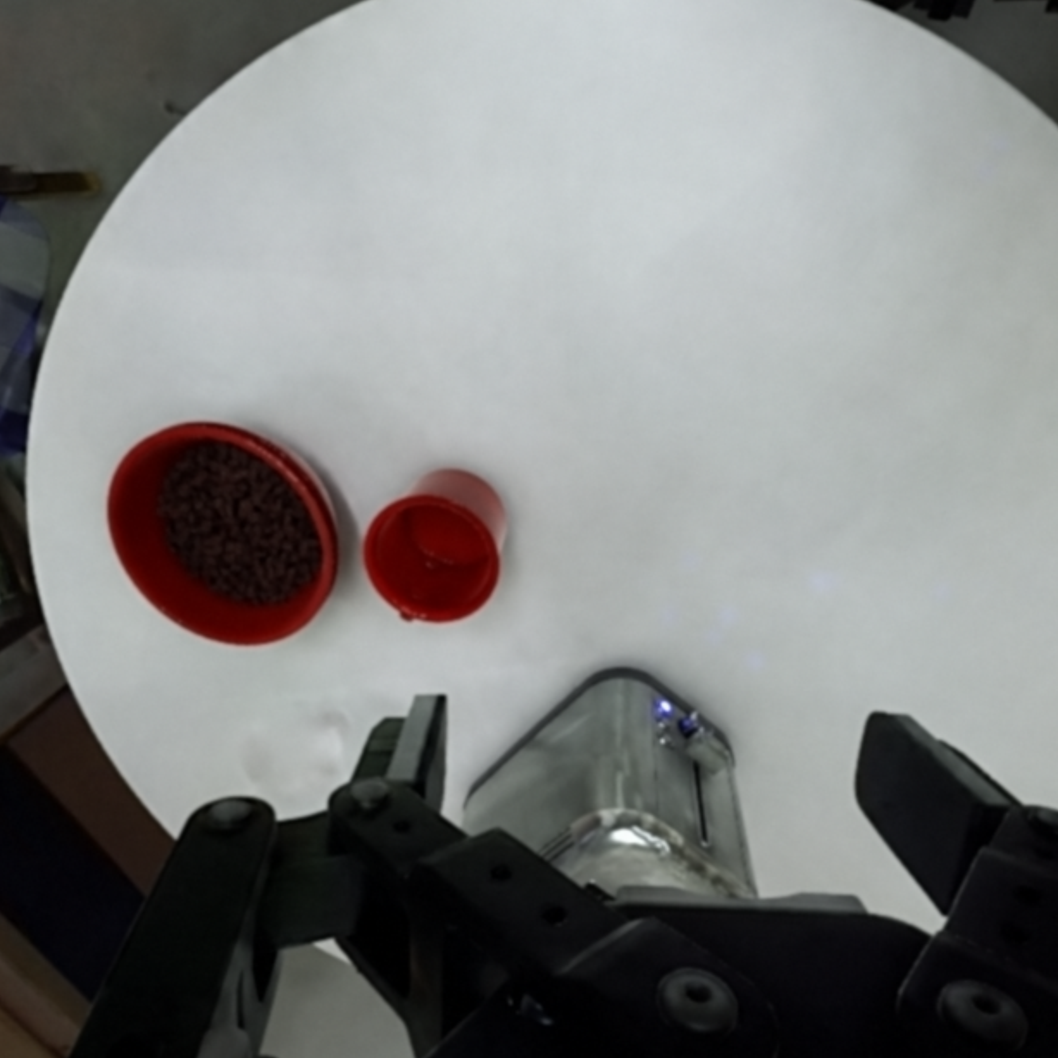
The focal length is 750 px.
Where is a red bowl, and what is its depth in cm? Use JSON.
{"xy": [149, 562], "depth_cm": 56.2}
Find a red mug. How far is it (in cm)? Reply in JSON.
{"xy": [431, 536], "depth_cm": 57.7}
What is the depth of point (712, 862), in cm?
47.0
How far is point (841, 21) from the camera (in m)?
0.404
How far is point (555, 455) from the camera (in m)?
0.538
